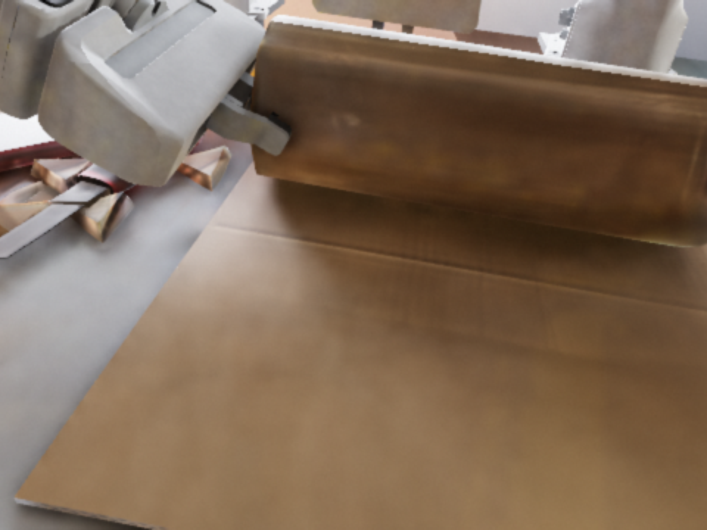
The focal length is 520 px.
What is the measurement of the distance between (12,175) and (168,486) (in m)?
0.303

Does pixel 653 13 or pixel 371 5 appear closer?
pixel 371 5

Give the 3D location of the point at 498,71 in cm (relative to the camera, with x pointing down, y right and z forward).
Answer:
(-12.5, 9.3, 33.7)

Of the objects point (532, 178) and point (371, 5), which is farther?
point (371, 5)

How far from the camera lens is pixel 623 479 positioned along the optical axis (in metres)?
0.236

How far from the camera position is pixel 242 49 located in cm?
35.8

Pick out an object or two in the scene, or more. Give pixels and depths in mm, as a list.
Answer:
- brown tube (589, 118): 326 mm
- small cardboard triangle scrap (201, 164): 421 mm

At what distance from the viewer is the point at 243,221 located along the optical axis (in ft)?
1.214

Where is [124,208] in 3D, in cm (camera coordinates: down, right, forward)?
(-4.0, -16.0, 36.7)

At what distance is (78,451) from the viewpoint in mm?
223

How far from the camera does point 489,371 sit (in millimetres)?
279

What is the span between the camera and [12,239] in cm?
32.0

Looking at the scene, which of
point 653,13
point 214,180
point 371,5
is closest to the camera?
point 214,180

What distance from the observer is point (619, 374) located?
0.287 meters

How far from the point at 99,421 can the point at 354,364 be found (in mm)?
121

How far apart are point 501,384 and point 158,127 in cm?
21.5

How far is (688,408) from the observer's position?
0.895 ft

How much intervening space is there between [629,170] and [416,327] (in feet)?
0.565
